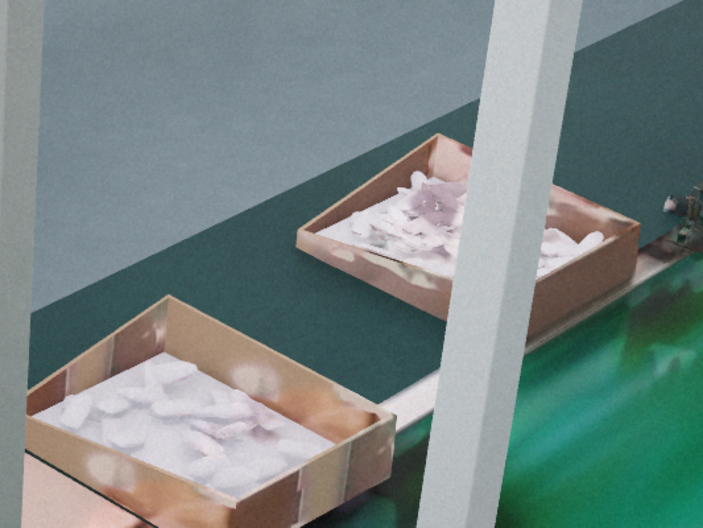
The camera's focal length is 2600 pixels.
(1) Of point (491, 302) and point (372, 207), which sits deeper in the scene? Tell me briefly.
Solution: The farther one is point (372, 207).
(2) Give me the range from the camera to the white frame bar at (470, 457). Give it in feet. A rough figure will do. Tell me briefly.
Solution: Approximately 5 feet.
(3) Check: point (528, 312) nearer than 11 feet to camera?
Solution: Yes.
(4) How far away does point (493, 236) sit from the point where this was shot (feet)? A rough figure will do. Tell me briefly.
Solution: It's 5 feet away.
